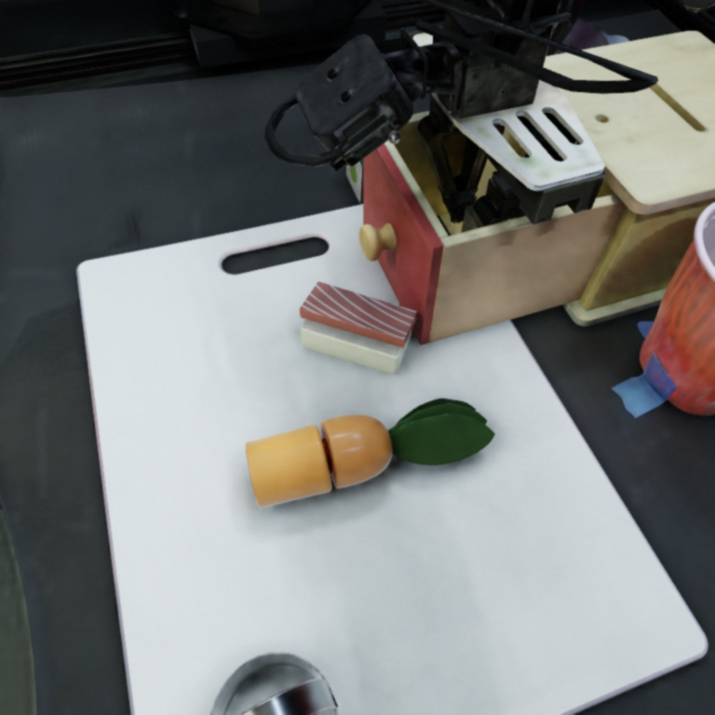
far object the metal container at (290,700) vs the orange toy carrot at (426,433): The orange toy carrot
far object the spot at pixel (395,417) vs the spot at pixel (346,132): The spot at pixel (395,417)
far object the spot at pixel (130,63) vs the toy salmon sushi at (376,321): The spot at pixel (130,63)
